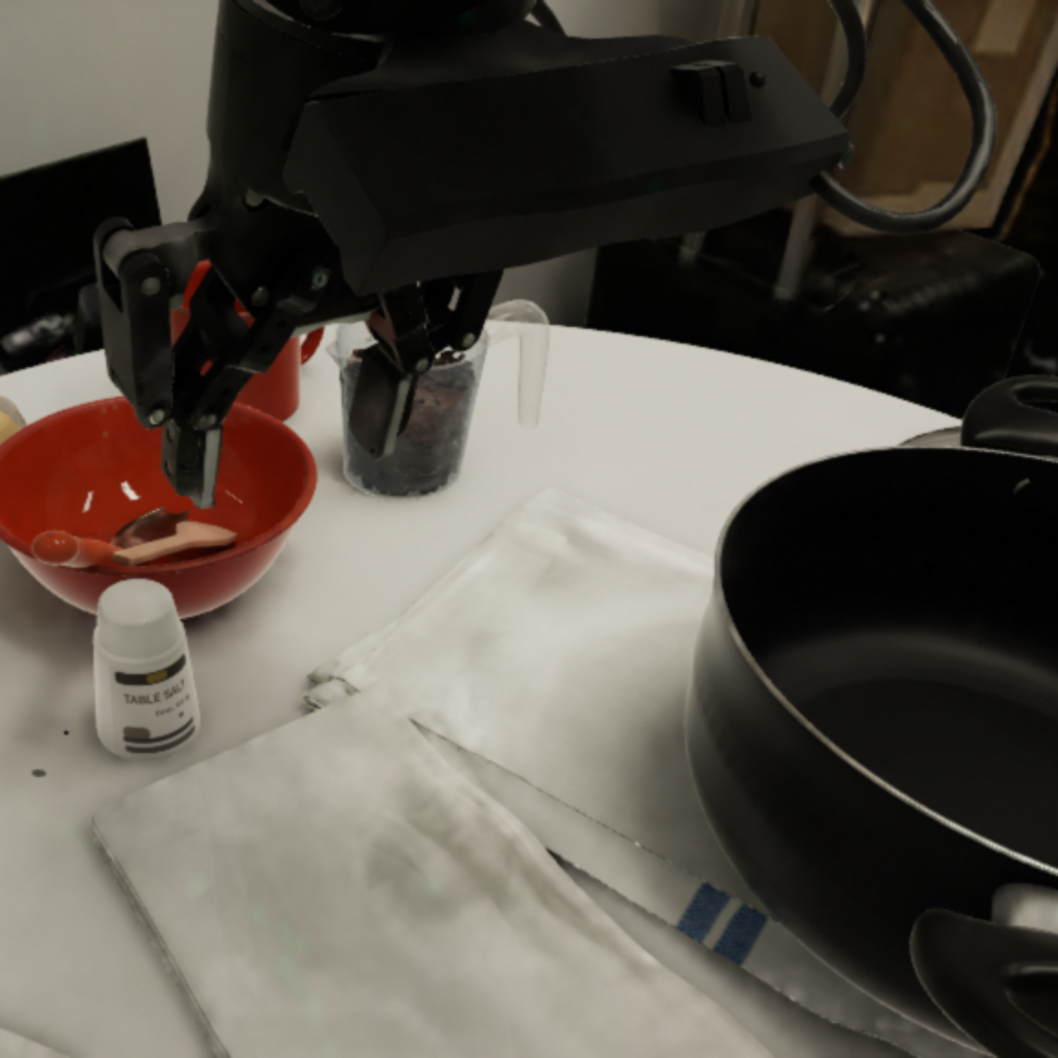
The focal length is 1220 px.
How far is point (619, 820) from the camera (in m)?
0.477
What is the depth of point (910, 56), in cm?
120.7
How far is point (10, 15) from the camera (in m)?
1.032
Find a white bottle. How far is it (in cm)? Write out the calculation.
Location: (169, 717)
Opposite edges: (95, 695), (194, 689)
Size in the image = sqrt((194 - 95)**2 + (695 - 689)**2) = 99 px
Real size ~ 4.0 cm
Distance = focal length * real size / size in the image = 1220 * 4.0 / 99 = 49.3 cm
